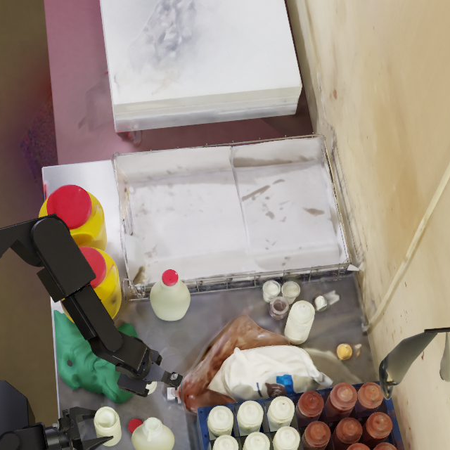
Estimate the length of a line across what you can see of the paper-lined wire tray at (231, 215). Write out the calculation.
True size ≈ 56.6 cm
Endpoints: (120, 226), (339, 205)
Size in the image = √((339 - 120)² + (226 - 205)²) = 220 px
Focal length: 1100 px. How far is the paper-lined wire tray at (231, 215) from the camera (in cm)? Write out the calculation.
Distance = focal length · true size / size in the image = 1100 · 56.6 / 220 = 283.0 cm
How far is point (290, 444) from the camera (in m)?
2.426
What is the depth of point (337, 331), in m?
2.704
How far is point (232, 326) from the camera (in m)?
2.711
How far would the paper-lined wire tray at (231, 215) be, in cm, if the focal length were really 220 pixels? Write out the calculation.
Distance = focal length · true size / size in the image = 220 · 56.6 / 220 = 56.6 cm
